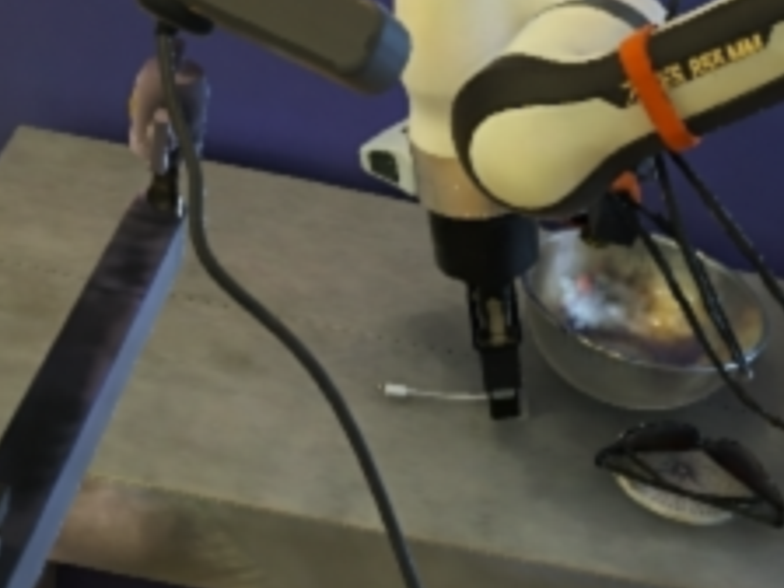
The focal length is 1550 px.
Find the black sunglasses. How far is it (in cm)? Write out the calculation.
Pixel: (670, 432)
Edge pixels: (620, 439), (780, 492)
Size in pixels = sqrt((780 - 620)^2 + (492 - 439)^2) = 169 px
Physical size ≈ 11.8 cm
Depth = focal length * physical size / size in pixels = 1550 * 11.8 / 169 = 108.2 cm
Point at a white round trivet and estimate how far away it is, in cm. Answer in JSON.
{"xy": [698, 470], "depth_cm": 112.2}
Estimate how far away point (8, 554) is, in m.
0.426
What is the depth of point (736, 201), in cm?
137.5
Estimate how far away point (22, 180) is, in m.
1.281
